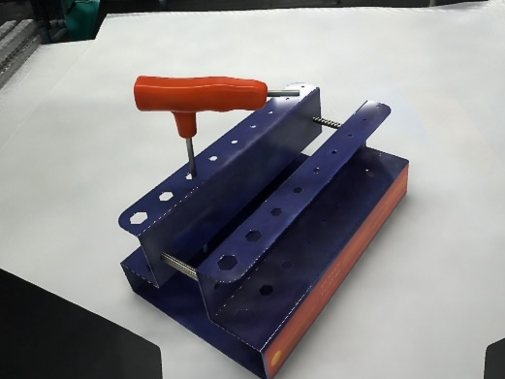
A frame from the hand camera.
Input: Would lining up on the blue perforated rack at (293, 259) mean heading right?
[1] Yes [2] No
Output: [2] No
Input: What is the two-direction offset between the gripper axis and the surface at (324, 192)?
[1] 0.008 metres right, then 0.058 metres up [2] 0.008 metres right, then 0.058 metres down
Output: [2] 0.008 metres right, then 0.058 metres down
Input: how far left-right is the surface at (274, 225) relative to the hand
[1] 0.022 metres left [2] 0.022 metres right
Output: [1] 0.022 metres left
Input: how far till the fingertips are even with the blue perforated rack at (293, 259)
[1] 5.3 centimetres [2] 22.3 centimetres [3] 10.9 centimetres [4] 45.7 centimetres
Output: [2] 22.3 centimetres
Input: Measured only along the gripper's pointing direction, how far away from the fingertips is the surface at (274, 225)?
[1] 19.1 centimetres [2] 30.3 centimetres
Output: [1] 19.1 centimetres
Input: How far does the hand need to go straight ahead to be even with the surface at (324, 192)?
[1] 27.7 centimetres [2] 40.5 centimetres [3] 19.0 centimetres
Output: [1] 27.7 centimetres
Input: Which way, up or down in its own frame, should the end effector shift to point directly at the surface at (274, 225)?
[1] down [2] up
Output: [1] down
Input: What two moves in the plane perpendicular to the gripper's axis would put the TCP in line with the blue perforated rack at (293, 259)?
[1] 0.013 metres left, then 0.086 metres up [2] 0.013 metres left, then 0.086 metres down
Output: [2] 0.013 metres left, then 0.086 metres down
